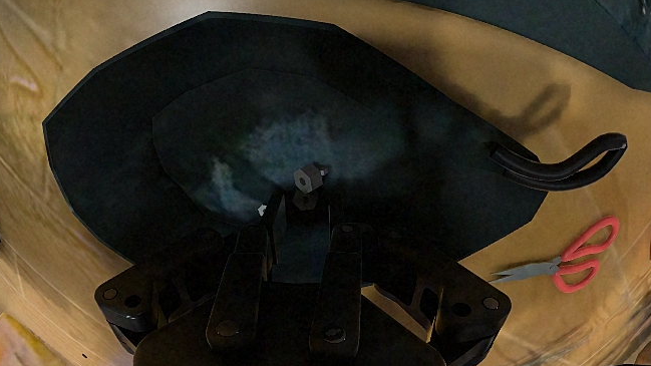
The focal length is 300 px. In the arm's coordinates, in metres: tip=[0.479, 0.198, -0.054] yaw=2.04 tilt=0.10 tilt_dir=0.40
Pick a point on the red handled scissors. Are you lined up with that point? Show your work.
Red handled scissors: pixel (546, 268)
Where the gripper would land: (307, 205)
Gap right in the picture ≈ 0.203 m
Gap up in the picture ≈ -0.076 m
Picture right, in the arm's axes = (cos(yaw), sin(yaw)) = (cos(2.04), sin(2.04)) = (-0.452, 0.892)
Picture up, in the arm's axes = (-sin(yaw), cos(yaw)) = (-0.892, -0.452)
Move = gap right × picture right + gap up × picture up = 0.203 × (-0.452, 0.892) + (-0.076) × (-0.892, -0.452) = (-0.024, 0.215) m
Goal = tip + move = (0.479, 0.198) + (-0.024, 0.215) = (0.455, 0.413) m
Length of the move = √((-0.024)² + 0.215²) = 0.216 m
Lined up (within 0.02 m)? 0.216 ≥ 0.02, so no
